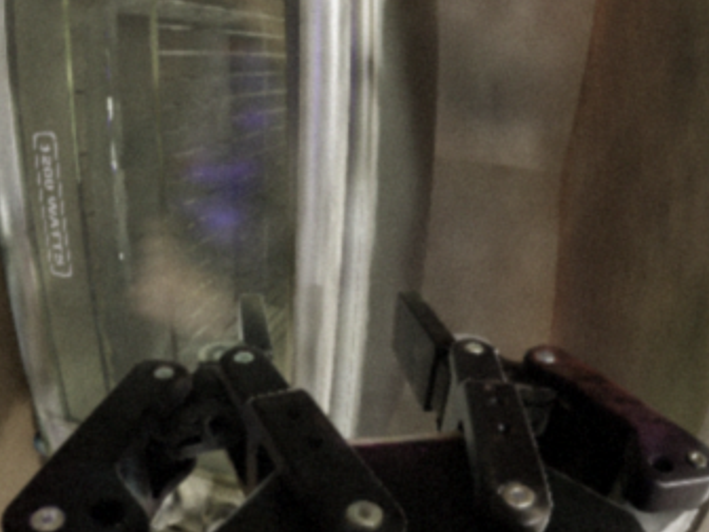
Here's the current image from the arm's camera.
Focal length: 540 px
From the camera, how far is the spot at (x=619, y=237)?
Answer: 14.6 inches
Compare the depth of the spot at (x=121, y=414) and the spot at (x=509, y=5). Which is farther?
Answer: the spot at (x=509, y=5)
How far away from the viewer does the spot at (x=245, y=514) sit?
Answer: 3.1 inches
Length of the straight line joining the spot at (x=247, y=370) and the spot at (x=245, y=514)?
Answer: 1.6 inches
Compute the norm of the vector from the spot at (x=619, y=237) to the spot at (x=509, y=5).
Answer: 11.8 inches
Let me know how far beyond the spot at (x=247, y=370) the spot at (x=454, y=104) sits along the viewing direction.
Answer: 22.6 inches
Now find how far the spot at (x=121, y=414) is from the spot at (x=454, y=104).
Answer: 26.1 inches
